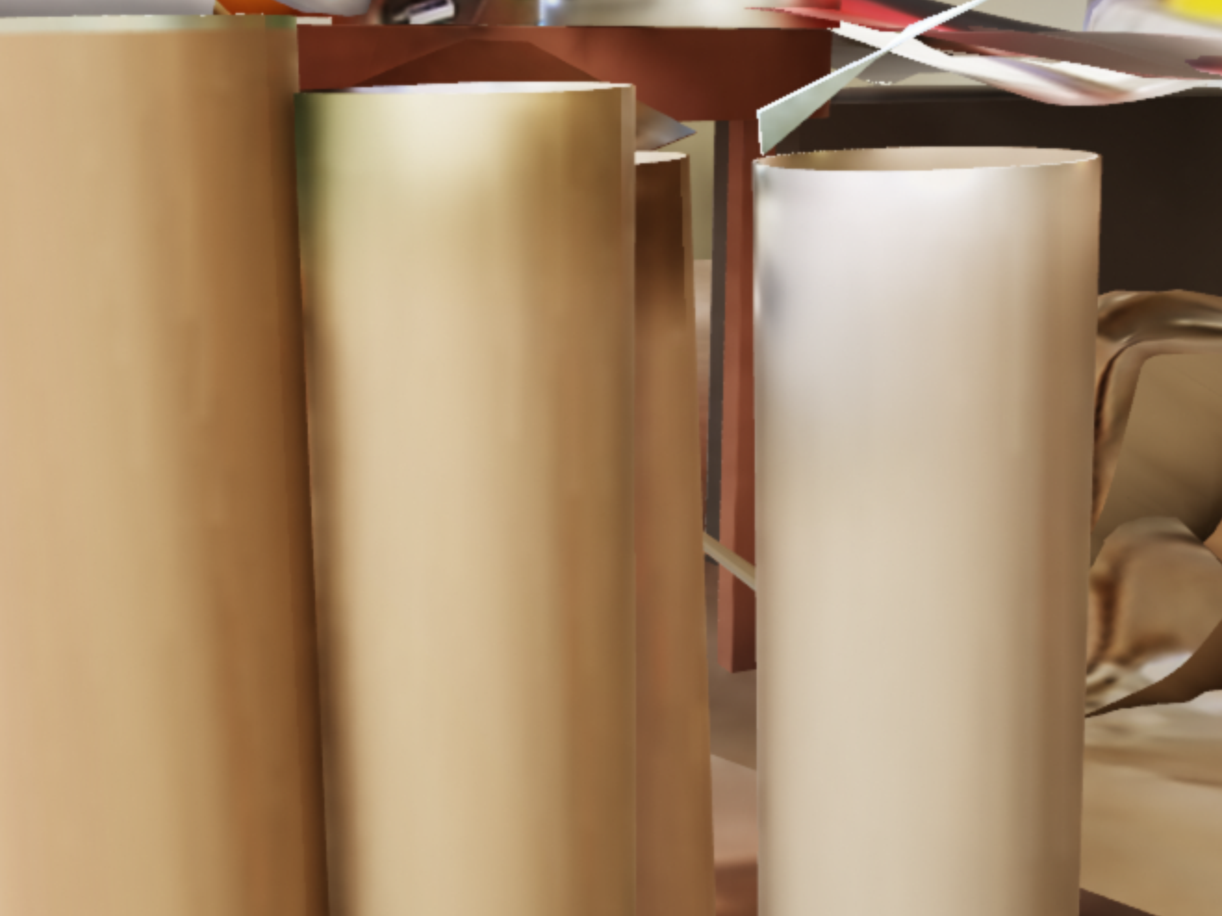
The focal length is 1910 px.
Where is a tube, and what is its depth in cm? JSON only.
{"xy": [903, 783], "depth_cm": 63.1}
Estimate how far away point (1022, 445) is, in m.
0.61
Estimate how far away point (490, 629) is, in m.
0.59
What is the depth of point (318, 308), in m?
0.58
